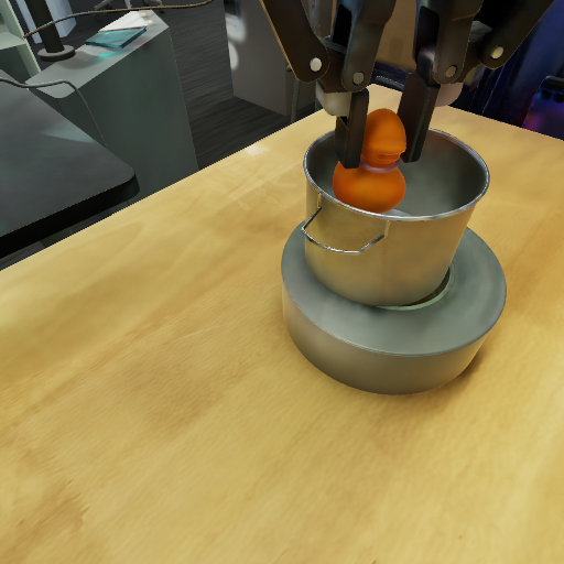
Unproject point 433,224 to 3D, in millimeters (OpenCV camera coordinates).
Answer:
(70, -27, 174)

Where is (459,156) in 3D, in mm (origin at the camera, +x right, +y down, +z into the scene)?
(101, -71, 216)

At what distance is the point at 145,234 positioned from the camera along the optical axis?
0.344 metres

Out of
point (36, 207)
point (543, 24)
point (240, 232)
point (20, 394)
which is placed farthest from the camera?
point (543, 24)

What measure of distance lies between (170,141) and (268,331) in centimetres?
121.9

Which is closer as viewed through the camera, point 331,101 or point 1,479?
point 331,101

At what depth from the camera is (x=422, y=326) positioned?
21.1cm

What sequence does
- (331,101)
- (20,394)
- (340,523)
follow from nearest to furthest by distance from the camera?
(331,101) < (340,523) < (20,394)

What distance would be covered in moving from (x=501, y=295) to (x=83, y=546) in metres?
0.261

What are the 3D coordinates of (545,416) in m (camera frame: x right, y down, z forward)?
(0.155, 0.079, 0.223)

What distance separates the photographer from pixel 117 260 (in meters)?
0.322

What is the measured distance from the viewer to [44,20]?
0.659 metres

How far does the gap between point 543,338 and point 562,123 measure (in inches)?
50.99

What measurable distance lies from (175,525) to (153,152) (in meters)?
1.212

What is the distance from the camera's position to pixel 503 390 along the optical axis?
0.769 ft

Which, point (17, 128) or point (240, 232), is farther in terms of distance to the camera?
point (17, 128)

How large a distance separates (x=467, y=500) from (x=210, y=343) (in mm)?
175

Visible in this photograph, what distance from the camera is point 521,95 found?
126.7 centimetres

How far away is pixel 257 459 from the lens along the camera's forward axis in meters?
0.211

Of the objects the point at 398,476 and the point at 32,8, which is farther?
the point at 32,8

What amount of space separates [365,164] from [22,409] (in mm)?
248

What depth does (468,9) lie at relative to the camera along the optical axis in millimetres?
139

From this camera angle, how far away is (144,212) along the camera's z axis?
1.203ft
